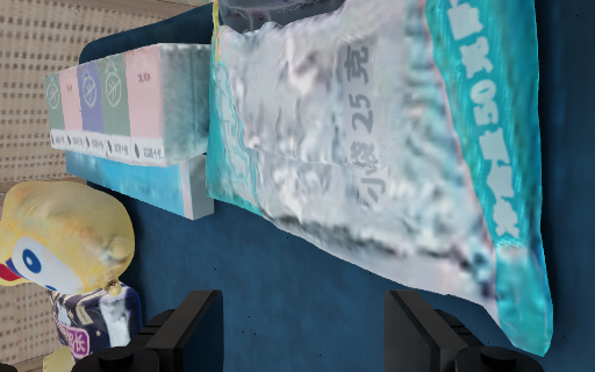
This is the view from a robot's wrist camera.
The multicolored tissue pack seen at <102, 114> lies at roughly 37.1 cm from the camera.
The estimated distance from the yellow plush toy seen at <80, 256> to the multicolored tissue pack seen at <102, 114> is 13.0 cm.
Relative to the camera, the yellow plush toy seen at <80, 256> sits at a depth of 40.9 cm.
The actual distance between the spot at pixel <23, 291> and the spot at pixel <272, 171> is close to 109.5 cm.
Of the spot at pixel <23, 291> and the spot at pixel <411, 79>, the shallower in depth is the spot at pixel <411, 79>.
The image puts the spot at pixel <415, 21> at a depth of 16.6 cm.
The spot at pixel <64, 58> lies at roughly 79.7 cm from the camera.
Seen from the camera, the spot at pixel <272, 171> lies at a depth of 24.0 cm.
